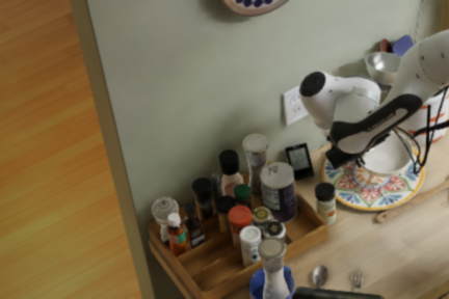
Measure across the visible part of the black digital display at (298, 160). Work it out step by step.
Physical size ≈ 8.7 cm
Endpoints: (295, 145), (303, 178)
Size in pixels = √((303 − 295)² + (178 − 145)²) = 34 px
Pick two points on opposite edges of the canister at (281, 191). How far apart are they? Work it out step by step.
Physical size ≈ 8.4 cm
Endpoints: (261, 194), (296, 190)
Size in pixels = √((296 − 261)² + (194 − 190)²) = 35 px
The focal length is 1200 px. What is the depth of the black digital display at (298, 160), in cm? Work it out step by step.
Depth = focal length × physical size / size in pixels = 1200 × 8.7 / 34 = 307.1 cm
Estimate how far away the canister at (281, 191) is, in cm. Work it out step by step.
Depth = focal length × physical size / size in pixels = 1200 × 8.4 / 35 = 288.0 cm
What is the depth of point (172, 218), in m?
2.838
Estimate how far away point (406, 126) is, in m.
3.107
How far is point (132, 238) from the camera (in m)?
3.083
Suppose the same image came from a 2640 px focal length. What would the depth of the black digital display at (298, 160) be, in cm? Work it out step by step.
Depth = focal length × physical size / size in pixels = 2640 × 8.7 / 34 = 675.5 cm
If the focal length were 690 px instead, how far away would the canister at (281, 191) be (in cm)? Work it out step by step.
Depth = focal length × physical size / size in pixels = 690 × 8.4 / 35 = 165.6 cm
